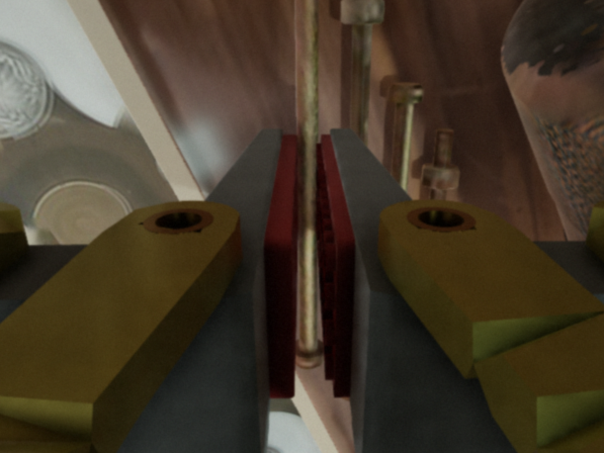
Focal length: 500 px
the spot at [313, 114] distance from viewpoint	10.0 cm
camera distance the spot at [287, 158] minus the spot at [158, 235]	4.5 cm
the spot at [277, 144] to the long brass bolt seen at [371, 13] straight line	4.0 cm
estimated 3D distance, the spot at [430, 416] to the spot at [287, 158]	5.2 cm
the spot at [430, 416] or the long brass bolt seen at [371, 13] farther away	the long brass bolt seen at [371, 13]
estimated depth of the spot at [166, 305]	3.1 cm
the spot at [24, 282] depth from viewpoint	4.4 cm
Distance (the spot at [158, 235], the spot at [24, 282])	1.3 cm
